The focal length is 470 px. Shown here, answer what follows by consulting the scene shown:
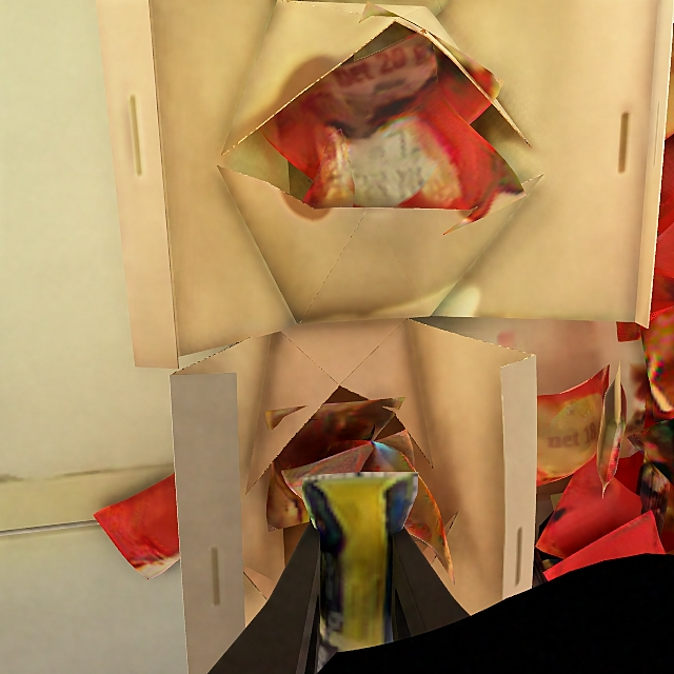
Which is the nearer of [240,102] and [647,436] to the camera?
[240,102]

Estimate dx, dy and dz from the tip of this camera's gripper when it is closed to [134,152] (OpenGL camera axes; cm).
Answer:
(-5.9, 10.2, -0.4)

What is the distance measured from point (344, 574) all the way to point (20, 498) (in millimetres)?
164

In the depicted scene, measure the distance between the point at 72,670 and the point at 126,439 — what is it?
11.5 centimetres

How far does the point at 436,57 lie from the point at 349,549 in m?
0.154

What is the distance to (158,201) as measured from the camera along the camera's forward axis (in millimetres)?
125

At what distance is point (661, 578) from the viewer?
0.014 metres

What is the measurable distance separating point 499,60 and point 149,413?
20.3 centimetres

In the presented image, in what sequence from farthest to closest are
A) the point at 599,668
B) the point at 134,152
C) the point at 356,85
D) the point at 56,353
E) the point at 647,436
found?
the point at 647,436, the point at 56,353, the point at 356,85, the point at 134,152, the point at 599,668

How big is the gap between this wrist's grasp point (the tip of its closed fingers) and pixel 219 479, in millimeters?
43

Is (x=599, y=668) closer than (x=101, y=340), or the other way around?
(x=599, y=668)

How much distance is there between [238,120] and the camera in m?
0.164

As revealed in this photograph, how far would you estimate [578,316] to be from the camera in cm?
18.4

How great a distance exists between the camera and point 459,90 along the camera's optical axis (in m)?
0.165

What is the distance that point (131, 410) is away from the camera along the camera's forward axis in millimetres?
203

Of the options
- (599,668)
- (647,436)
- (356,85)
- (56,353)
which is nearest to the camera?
(599,668)

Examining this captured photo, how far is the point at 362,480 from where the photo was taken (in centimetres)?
11.3

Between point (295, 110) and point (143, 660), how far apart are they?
25.2 cm

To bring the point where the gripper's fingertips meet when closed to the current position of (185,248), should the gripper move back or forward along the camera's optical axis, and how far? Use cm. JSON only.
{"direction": "forward", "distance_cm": 3.0}

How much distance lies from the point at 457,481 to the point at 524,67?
0.161 meters

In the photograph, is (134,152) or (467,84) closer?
(134,152)

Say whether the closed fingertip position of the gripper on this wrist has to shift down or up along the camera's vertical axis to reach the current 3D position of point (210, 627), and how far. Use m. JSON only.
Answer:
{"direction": "down", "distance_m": 0.036}

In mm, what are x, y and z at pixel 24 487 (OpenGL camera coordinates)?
(-133, -64, -201)

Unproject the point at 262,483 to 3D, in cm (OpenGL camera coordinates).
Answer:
(-3.1, -6.1, -19.5)

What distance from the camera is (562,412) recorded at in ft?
0.691

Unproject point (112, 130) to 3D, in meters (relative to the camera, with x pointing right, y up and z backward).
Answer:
(-0.061, 0.056, -0.128)

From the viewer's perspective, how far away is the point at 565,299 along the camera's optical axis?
7.32 inches
